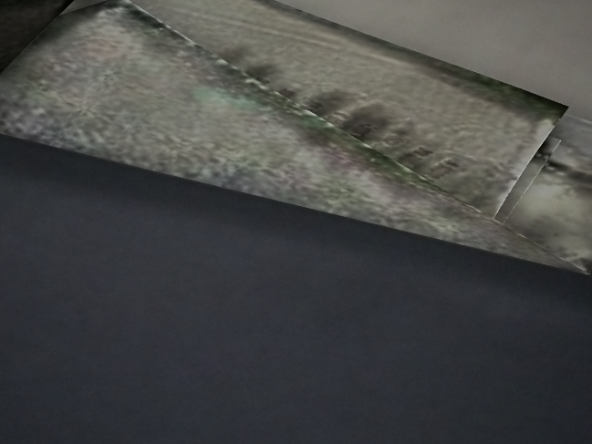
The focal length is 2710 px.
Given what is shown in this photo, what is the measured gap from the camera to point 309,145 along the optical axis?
0.591 meters

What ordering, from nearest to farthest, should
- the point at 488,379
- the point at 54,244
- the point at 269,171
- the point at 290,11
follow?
the point at 488,379 → the point at 54,244 → the point at 269,171 → the point at 290,11

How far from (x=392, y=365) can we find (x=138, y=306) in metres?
0.052

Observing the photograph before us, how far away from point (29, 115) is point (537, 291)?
0.432 ft

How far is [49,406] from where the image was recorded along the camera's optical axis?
50.2 centimetres

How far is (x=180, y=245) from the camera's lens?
1.766 feet

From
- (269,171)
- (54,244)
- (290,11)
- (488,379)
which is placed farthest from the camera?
(290,11)

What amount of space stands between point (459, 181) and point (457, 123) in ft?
0.069

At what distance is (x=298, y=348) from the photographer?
1.684 feet

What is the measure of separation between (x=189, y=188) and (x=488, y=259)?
0.211ft

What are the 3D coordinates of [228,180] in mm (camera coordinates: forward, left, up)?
(580, 14, 9)

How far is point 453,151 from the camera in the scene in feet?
2.003

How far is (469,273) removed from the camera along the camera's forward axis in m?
0.529

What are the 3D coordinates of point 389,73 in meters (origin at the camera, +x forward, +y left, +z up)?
(0.635, -0.022, 0.035)

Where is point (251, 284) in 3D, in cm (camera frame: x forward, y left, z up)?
(52.8, 0.9, -1.2)

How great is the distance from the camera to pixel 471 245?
1.849 ft

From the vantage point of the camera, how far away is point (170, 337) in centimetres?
51.6

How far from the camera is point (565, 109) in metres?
0.624

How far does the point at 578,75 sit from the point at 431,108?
5.7 centimetres

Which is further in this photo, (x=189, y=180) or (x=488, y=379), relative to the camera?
(x=189, y=180)

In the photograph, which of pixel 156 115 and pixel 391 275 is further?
pixel 156 115

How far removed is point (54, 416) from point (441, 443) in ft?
0.234

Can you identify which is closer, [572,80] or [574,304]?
[574,304]
